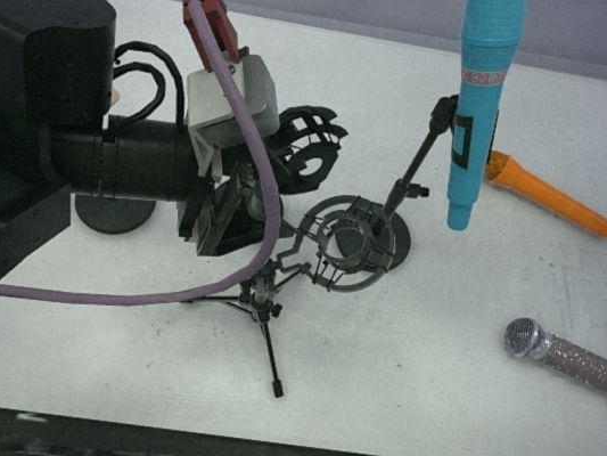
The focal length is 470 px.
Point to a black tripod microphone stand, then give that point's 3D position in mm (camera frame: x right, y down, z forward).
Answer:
(263, 308), at (-47, 94, 552)

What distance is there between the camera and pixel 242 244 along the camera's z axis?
0.389m

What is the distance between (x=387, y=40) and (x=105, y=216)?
0.602 metres

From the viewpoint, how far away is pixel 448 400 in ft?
2.028

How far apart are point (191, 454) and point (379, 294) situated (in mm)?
317

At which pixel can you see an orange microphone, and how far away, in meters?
(525, 186), 0.744 meters

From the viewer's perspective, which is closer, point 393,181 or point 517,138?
point 393,181

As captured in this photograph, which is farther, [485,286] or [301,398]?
[485,286]

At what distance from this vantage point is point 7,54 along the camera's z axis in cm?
22.8

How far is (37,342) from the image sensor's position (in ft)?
1.907

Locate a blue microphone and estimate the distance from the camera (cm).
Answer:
(482,45), 36.1 cm

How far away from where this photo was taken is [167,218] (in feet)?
2.214

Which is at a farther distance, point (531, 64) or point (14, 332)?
point (531, 64)

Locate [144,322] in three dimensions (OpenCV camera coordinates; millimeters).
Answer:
(-206, 121, 609)

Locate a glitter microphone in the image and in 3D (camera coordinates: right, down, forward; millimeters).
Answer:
(569, 357), at (352, 171, 620)

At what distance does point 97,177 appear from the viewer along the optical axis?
0.304m

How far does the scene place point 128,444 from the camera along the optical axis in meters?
0.559

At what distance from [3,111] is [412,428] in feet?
1.823

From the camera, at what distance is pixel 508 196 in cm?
77.3

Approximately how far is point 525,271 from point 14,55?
0.700 meters

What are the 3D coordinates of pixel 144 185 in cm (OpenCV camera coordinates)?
(-10.7, -2.9, 31.7)
